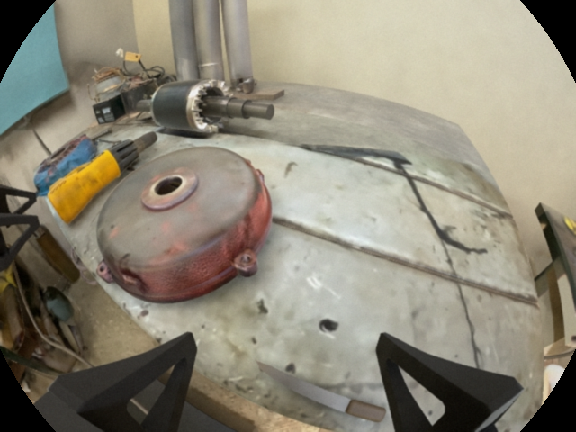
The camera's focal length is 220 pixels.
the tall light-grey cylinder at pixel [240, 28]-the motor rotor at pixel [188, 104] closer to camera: motor rotor
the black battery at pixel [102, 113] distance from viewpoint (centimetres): 58.5
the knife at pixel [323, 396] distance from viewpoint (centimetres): 12.8
